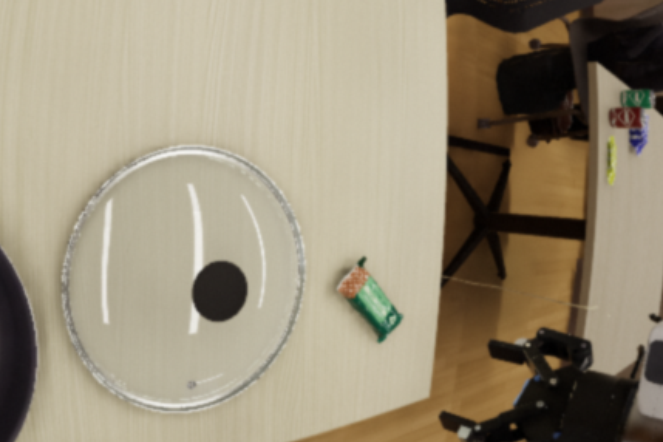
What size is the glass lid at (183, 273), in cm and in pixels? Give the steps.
Actual size ≈ 27.5 cm
Edge pixels: (183, 145), (183, 412)
Size in the image = 412 - 145 = 267 px
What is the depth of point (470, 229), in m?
2.016
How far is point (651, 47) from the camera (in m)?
1.383
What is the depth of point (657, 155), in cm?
152.7
